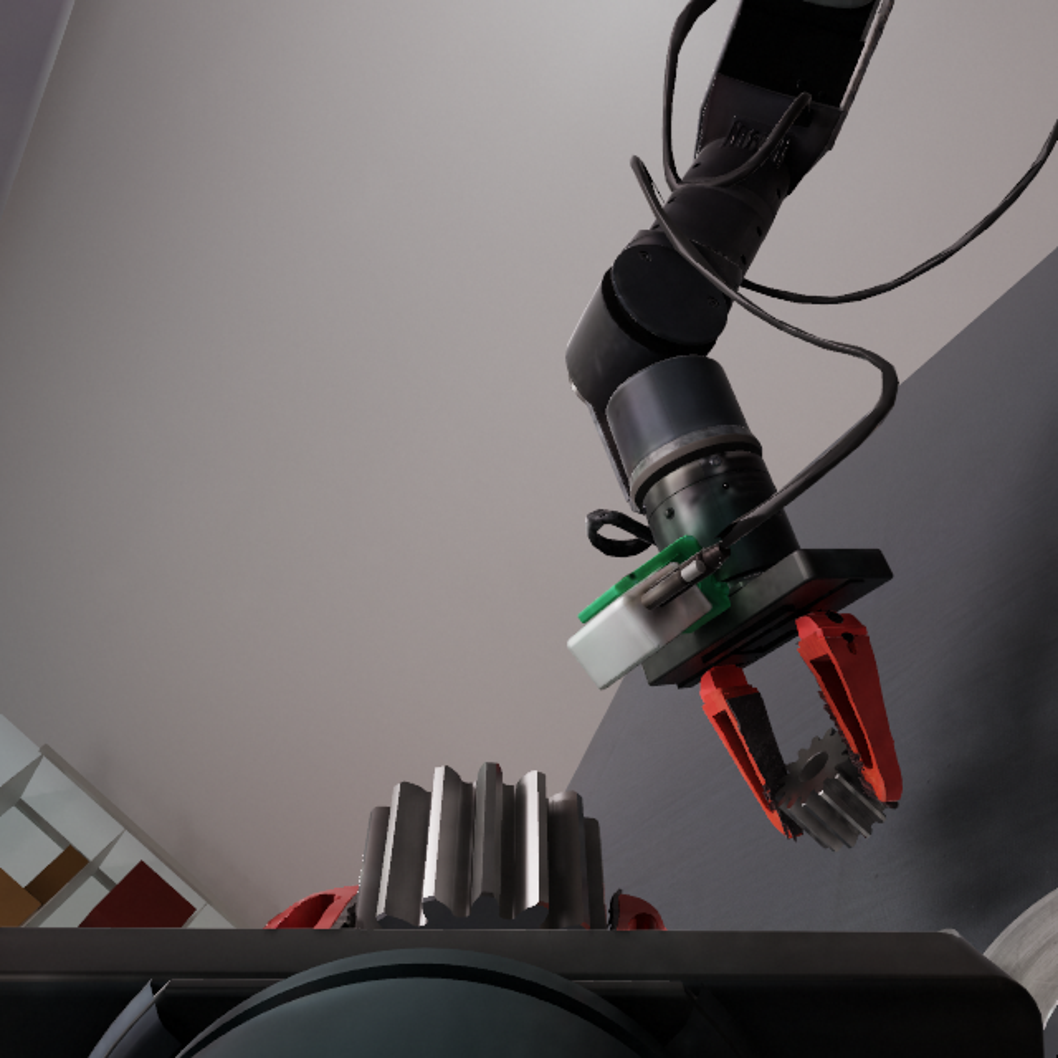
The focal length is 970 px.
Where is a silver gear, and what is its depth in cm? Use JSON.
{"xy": [809, 795], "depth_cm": 37.1}
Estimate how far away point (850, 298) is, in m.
0.611
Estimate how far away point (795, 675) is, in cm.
75.2
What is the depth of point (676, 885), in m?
0.641
